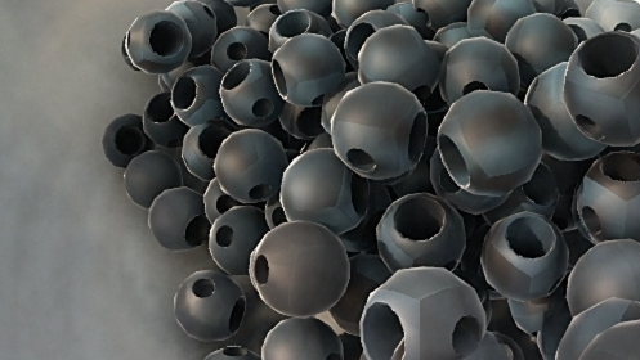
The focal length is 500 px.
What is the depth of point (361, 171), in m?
0.087
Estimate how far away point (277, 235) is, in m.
0.086
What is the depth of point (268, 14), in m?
0.137
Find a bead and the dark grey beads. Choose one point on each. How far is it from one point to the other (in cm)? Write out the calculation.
Bead: pixel (282, 269), depth ≈ 8.2 cm
Dark grey beads: pixel (388, 167), depth ≈ 8.5 cm
Gap in the image plane ≈ 2.5 cm
Depth gap = 8.5 − 8.2 = 0.3 cm
Distance = √(gap in the image plane² + depth gap²) = √(2.5² + 0.3²) = 2.5 cm
